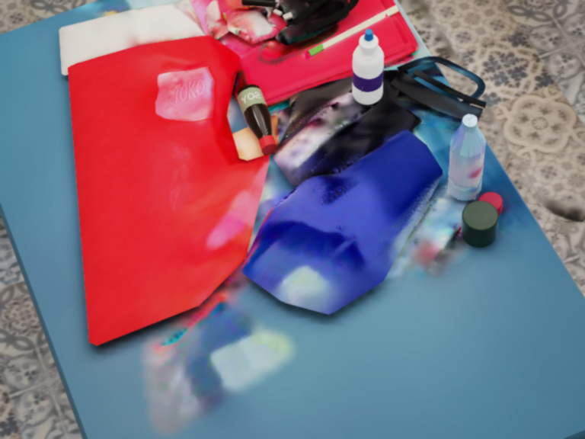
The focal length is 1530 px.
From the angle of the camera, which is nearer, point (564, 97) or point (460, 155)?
point (460, 155)

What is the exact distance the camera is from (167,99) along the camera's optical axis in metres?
2.989

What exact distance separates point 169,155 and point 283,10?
16.77 inches

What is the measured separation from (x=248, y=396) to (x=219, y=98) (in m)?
0.641

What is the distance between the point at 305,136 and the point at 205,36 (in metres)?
0.346

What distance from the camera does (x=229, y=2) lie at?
10.387 feet

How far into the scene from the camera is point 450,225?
111.98 inches

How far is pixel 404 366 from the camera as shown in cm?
268.3

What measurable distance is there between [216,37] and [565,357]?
973mm

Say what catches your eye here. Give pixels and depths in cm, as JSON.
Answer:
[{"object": "dark sauce bottle", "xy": [250, 97], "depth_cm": 298.6}, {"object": "white folded cloth", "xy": [176, 17], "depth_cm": 313.8}, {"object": "red bag", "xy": [129, 132], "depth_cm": 294.8}, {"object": "dark green cylinder", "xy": [477, 219], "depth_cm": 277.3}]

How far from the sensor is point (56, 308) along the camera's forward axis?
279.8cm

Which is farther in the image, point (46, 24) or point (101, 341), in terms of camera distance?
point (46, 24)

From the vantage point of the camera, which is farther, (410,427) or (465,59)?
(465,59)

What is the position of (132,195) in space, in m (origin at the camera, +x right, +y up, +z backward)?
(-0.301, 0.045, -2.865)

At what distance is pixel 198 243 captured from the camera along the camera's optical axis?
279.7 cm

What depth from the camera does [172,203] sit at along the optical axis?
285.1 centimetres

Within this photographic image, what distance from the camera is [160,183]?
2.871 meters

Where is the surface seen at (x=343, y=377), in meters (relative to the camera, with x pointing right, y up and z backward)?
(0.090, -0.277, -2.679)
